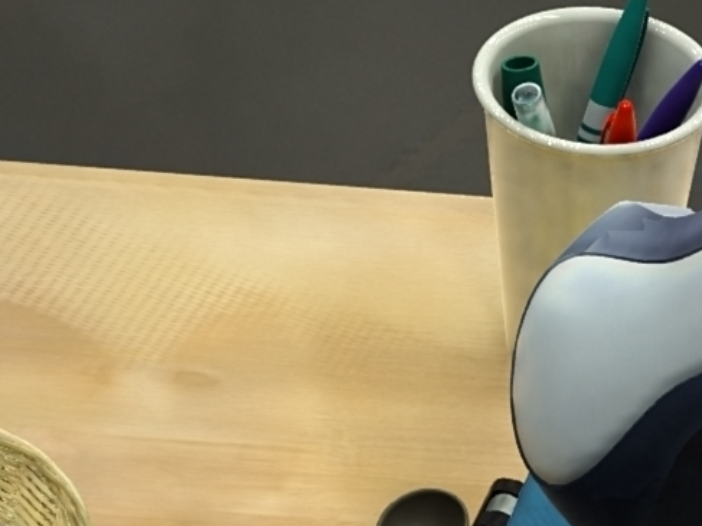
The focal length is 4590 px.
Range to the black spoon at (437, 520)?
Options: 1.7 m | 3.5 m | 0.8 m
1.7 m
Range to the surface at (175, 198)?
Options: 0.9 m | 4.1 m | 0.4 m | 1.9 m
1.9 m
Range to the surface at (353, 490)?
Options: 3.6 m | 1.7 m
1.7 m
